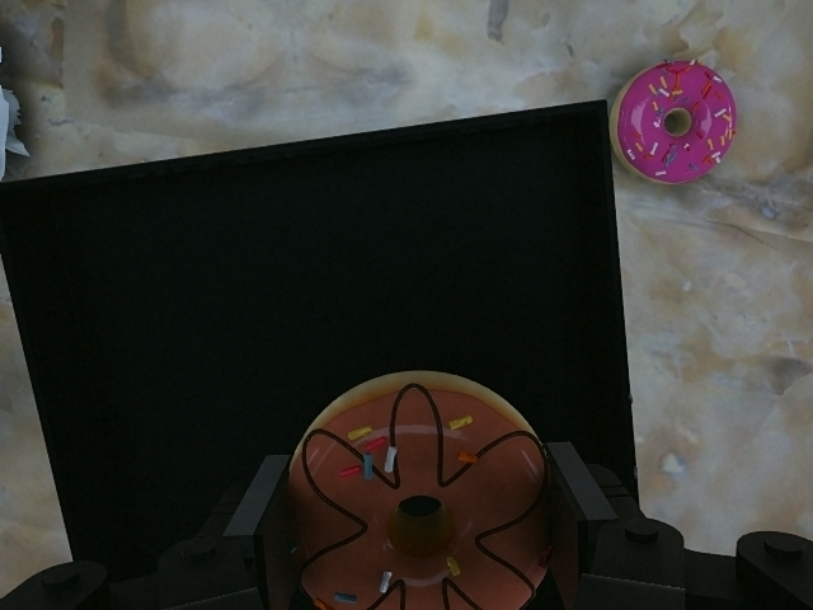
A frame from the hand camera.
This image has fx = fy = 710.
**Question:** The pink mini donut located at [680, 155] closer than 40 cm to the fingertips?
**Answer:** Yes

